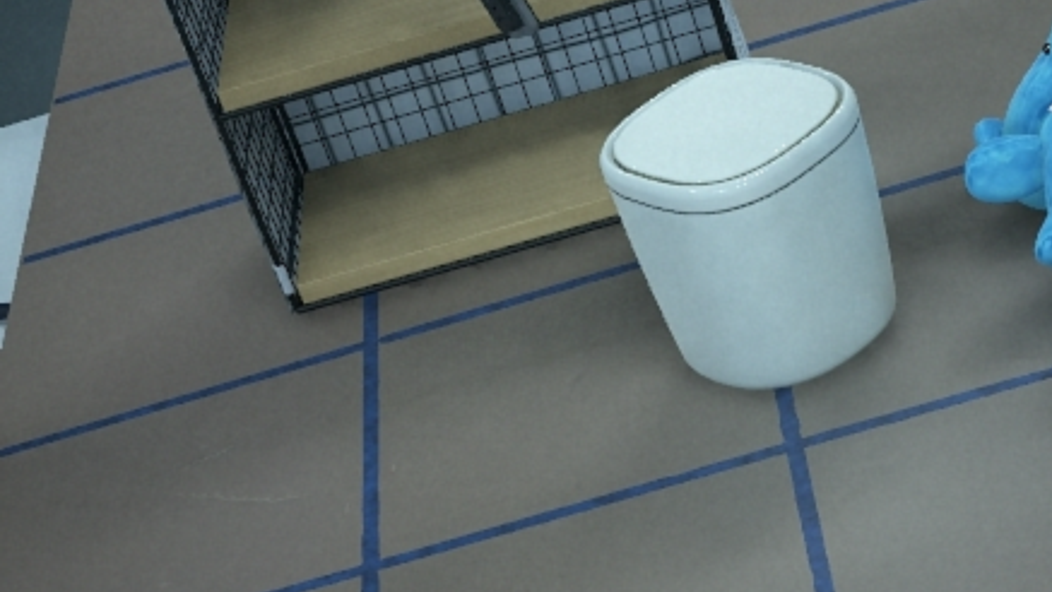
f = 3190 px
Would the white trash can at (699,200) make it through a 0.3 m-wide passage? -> yep
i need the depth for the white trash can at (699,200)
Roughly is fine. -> 1.7 m
